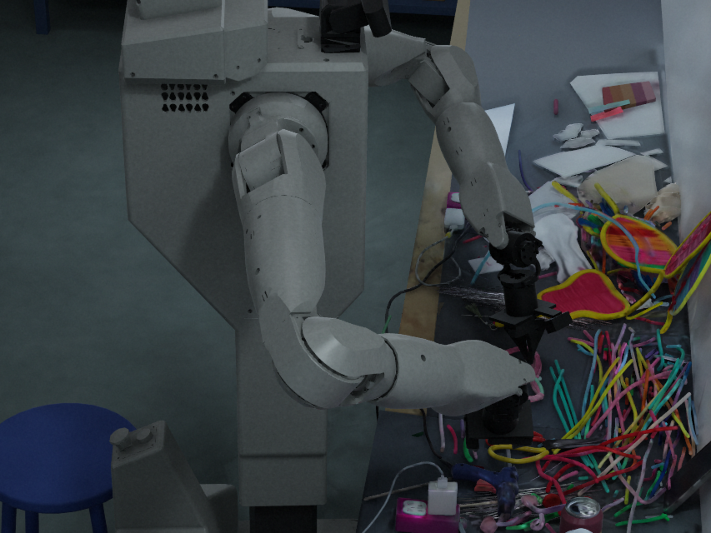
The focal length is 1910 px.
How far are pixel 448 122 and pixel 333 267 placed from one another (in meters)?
0.445

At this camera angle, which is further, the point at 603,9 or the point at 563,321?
the point at 603,9

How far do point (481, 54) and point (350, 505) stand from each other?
3.667 ft

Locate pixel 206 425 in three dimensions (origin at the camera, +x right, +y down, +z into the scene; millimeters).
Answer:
(-354, 379, 4541)

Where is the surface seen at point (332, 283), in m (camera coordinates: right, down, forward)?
(-0.039, 0.028, 3.165)

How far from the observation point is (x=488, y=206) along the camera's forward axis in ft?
10.881

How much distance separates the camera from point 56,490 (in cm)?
362.6

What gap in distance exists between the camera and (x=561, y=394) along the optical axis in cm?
339.6

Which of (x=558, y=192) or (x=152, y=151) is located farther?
(x=558, y=192)

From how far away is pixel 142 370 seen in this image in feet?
15.516

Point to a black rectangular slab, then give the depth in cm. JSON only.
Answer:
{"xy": [685, 475], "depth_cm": 312.4}

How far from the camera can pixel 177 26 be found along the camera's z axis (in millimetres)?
2887

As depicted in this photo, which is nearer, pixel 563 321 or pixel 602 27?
pixel 563 321

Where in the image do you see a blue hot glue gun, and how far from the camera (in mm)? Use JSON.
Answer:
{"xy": [504, 489], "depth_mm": 3135}

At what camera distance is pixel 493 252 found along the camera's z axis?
10.864 feet

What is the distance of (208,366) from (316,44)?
186.0 centimetres

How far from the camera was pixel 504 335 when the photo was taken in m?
3.560

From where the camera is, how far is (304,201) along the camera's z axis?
2.766m

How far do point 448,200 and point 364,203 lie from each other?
841 millimetres
